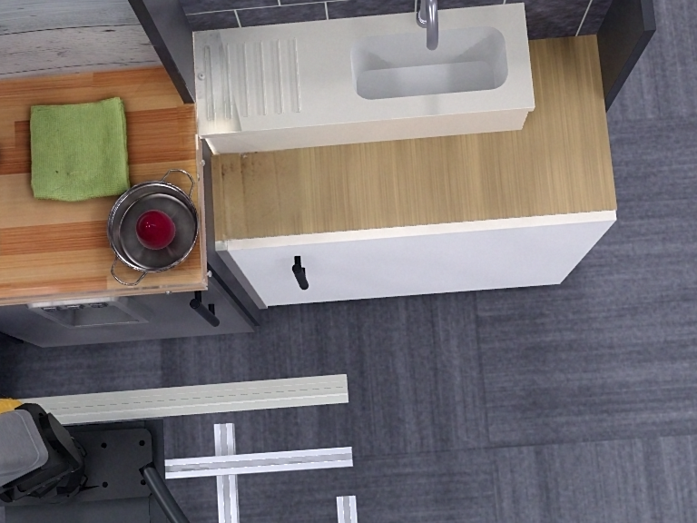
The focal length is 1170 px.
(1) So how far away from us is the green cloth near (90, 158) in this picture?
Solution: 1.27 meters
(2) How far away from the viewer does the dark red rounded cone near (150, 232) sit?
Solution: 1.22 meters
(3) distance camera the point at (407, 522)
Solution: 1.78 meters
